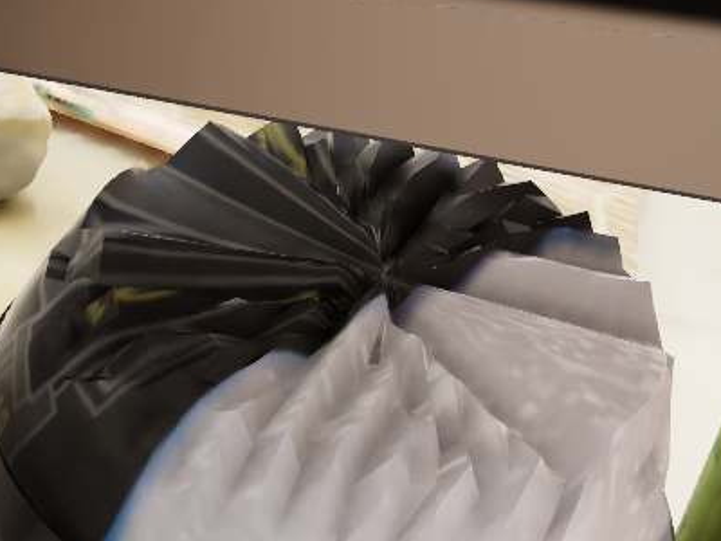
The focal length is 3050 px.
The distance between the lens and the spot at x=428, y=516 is 613 mm.
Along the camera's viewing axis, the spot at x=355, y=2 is 460 mm out.
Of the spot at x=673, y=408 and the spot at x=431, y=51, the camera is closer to the spot at x=431, y=51.
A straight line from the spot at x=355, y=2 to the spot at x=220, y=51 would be 22 mm long.
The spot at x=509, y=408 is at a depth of 641 mm.
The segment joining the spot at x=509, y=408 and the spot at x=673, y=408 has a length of 379 mm.
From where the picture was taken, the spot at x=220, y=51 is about 460 mm away.
